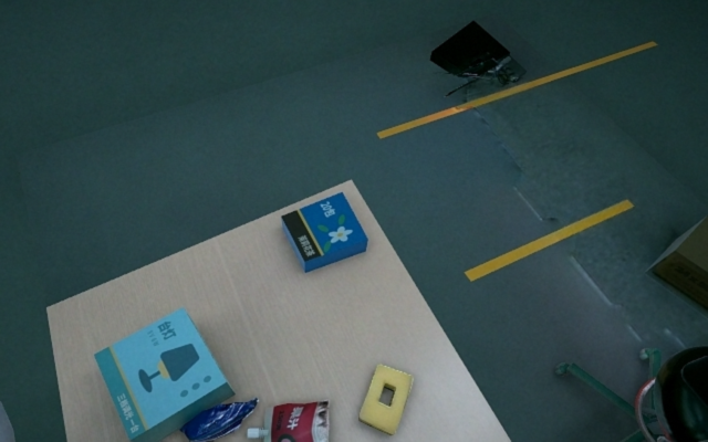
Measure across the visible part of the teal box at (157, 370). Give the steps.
Physical size ≈ 16.6 cm
Endpoints: (136, 331), (185, 422)
Apparent size = sqrt((185 - 136)^2 + (422 - 331)^2) = 103 px
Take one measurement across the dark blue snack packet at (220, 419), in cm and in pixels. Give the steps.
Physical size ≈ 4.8 cm
Endpoints: (215, 405), (226, 434)
Apparent size = sqrt((226 - 215)^2 + (434 - 405)^2) = 31 px
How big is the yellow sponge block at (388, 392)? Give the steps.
Physical size ≈ 10.1 cm
Endpoints: (375, 428), (397, 370)
Apparent size = sqrt((397 - 375)^2 + (428 - 370)^2) = 62 px
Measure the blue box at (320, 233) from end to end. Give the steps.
Physical size ≈ 14.6 cm
Endpoints: (291, 246), (358, 219)
Apparent size = sqrt((358 - 291)^2 + (246 - 219)^2) = 72 px
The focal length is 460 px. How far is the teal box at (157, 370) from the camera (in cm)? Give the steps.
Distance = focal length * physical size / apparent size = 460 * 16.6 / 103 = 74.1 cm
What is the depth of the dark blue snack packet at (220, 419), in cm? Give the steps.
Distance = focal length * physical size / apparent size = 460 * 4.8 / 31 = 71.2 cm
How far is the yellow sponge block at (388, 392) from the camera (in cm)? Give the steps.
Distance = focal length * physical size / apparent size = 460 * 10.1 / 62 = 74.9 cm
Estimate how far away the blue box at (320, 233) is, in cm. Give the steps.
Distance = focal length * physical size / apparent size = 460 * 14.6 / 72 = 93.3 cm
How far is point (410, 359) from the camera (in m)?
0.84
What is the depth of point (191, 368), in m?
0.72
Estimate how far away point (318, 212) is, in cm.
94.1
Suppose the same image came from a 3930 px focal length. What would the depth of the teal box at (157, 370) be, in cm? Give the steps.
Distance = focal length * physical size / apparent size = 3930 * 16.6 / 103 = 633.4 cm
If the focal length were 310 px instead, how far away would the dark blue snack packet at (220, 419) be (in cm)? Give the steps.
Distance = focal length * physical size / apparent size = 310 * 4.8 / 31 = 48.0 cm
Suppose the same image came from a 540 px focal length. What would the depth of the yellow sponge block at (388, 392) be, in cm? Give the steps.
Distance = focal length * physical size / apparent size = 540 * 10.1 / 62 = 88.0 cm
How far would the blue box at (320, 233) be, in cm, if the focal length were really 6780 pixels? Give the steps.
Distance = focal length * physical size / apparent size = 6780 * 14.6 / 72 = 1374.8 cm
